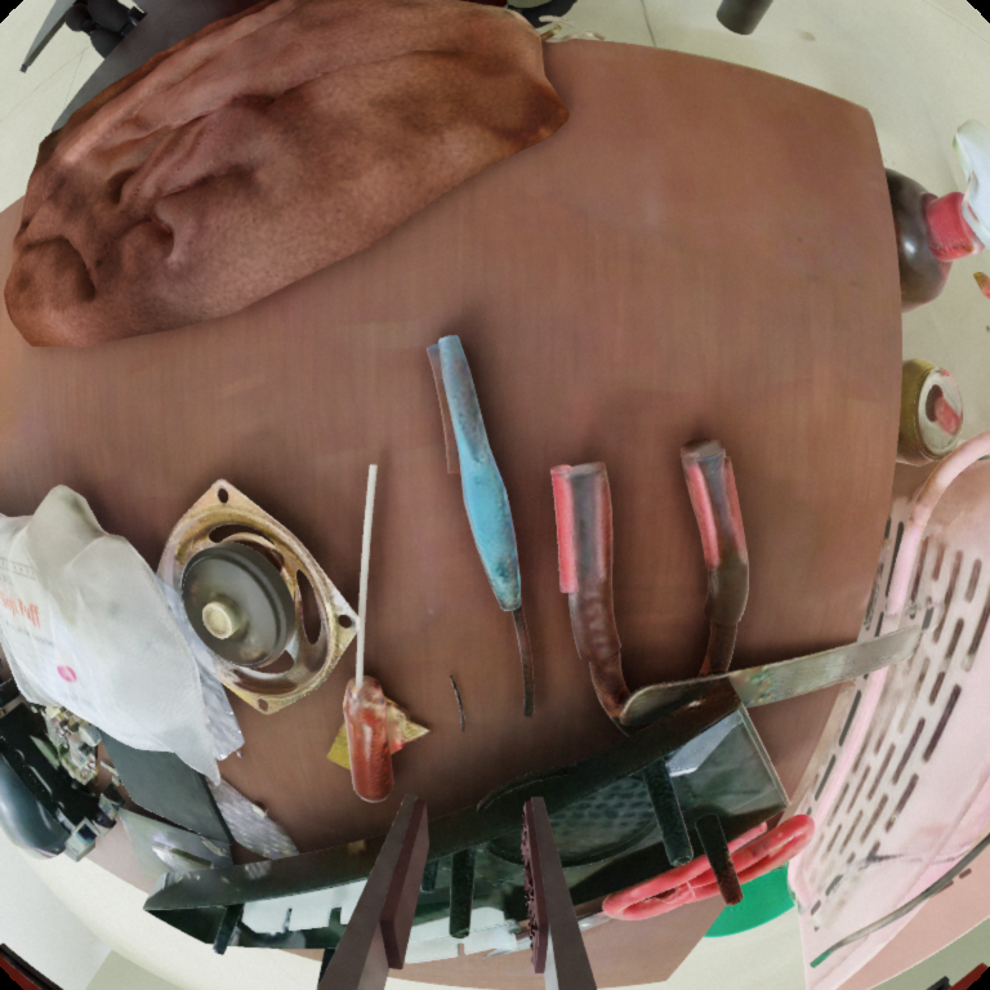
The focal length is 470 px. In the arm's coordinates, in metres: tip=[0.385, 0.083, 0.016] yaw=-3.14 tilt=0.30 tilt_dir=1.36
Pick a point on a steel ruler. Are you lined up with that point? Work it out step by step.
Steel ruler: pixel (649, 698)
Going straight down, the gripper lands at: (488, 718)
Gap right in the image ≈ 0.058 m
Gap up in the image ≈ 0.023 m
Image right, in the arm's axes = (cos(yaw), sin(yaw)) = (cos(-3.14), sin(-3.14)) = (-1.000, -0.002)
Image up, in the arm's axes = (-sin(yaw), cos(yaw)) = (0.002, -1.000)
Move = gap right × image right + gap up × image up = 0.058 × (-1.000, -0.002) + 0.023 × (0.002, -1.000) = (-0.058, -0.023) m
Goal = tip + move = (0.385, 0.083) + (-0.058, -0.023) = (0.327, 0.060) m
Distance to move = √((-0.058)² + (-0.023)²) = 0.062 m
Lined up (within 0.02 m)? 0.062 ≥ 0.02, so no
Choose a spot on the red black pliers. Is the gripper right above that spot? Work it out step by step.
Red black pliers: pixel (593, 583)
Going straight down, the gripper lands at: (488, 718)
Gap right in the image ≈ 0.034 m
Gap up in the image ≈ 0.068 m
Image right, in the arm's axes = (cos(yaw), sin(yaw)) = (cos(-3.14), sin(-3.14)) = (-1.000, -0.002)
Image up, in the arm's axes = (-sin(yaw), cos(yaw)) = (0.002, -1.000)
Move = gap right × image right + gap up × image up = 0.034 × (-1.000, -0.002) + 0.068 × (0.002, -1.000) = (-0.034, -0.068) m
Goal = tip + move = (0.385, 0.083) + (-0.034, -0.068) = (0.351, 0.015) m
Distance to move = √((-0.034)² + (-0.068)²) = 0.076 m
Lined up (within 0.02 m)? 0.076 ≥ 0.02, so no
